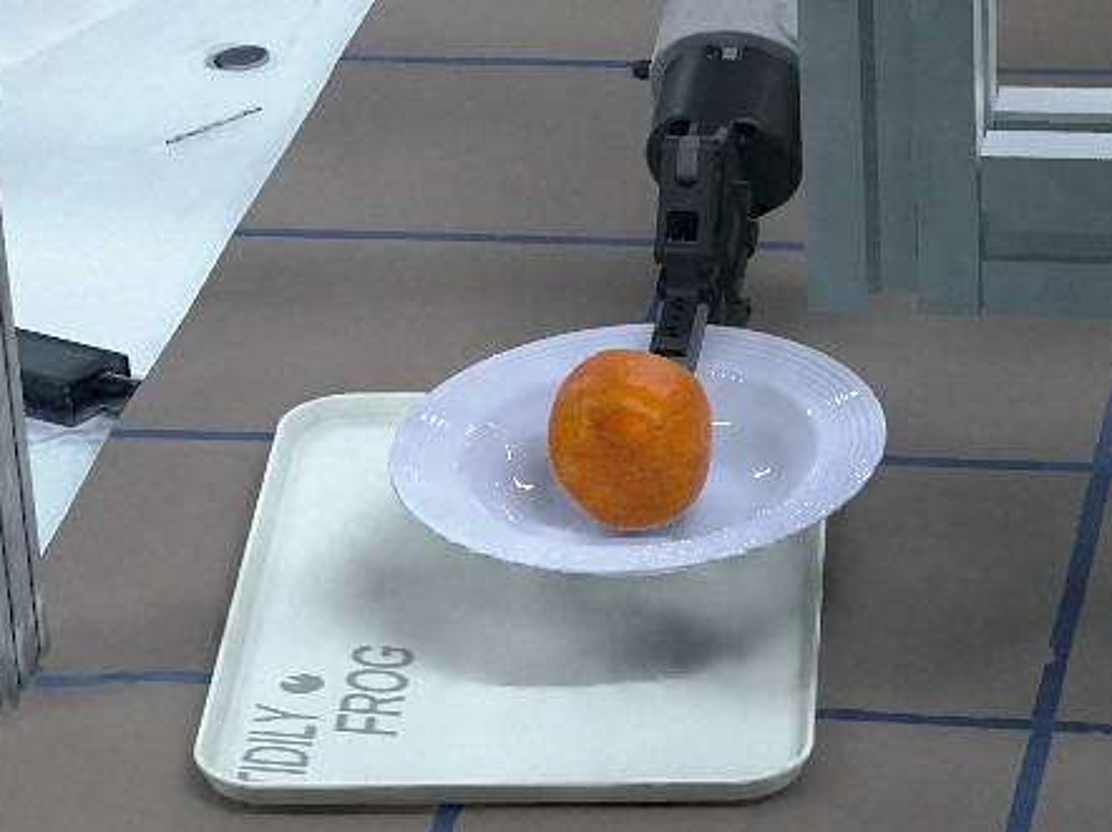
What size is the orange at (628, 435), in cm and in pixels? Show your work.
True size ≈ 8.0 cm
Edge pixels: (628, 350), (628, 530)
Apparent size = 530 - 350 = 180 px
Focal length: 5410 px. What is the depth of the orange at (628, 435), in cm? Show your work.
Depth = focal length × true size / apparent size = 5410 × 8.0 / 180 = 240.4 cm
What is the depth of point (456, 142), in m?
2.929
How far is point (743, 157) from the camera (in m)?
2.518
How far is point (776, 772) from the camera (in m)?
2.266
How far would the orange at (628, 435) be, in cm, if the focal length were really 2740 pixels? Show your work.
Depth = focal length × true size / apparent size = 2740 × 8.0 / 180 = 121.8 cm
